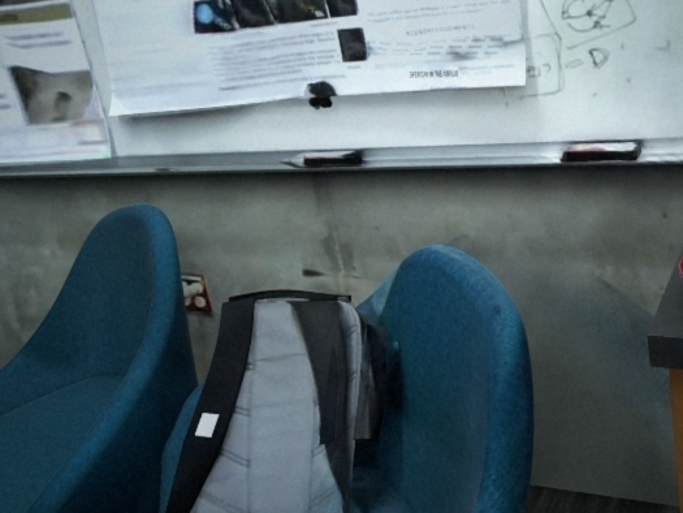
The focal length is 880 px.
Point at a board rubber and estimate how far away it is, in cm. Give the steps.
Location: (602, 155)
Edges: (559, 153), (641, 150)
Span in pixels = √((641 - 559)² + (153 - 150)²) = 82 px
Real span ≈ 14.9 cm
Distance = focal length × real span / span in pixels = 880 × 14.9 / 82 = 159.9 cm
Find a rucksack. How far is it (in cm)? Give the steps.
Location: (319, 382)
Edges: (199, 398), (383, 415)
Span in pixels = √((383 - 199)² + (415 - 398)²) = 185 px
Real span ≈ 29.4 cm
Distance = focal length × real span / span in pixels = 880 × 29.4 / 185 = 139.8 cm
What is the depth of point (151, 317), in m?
1.626
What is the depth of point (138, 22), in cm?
204.0
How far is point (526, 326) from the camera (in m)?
1.930
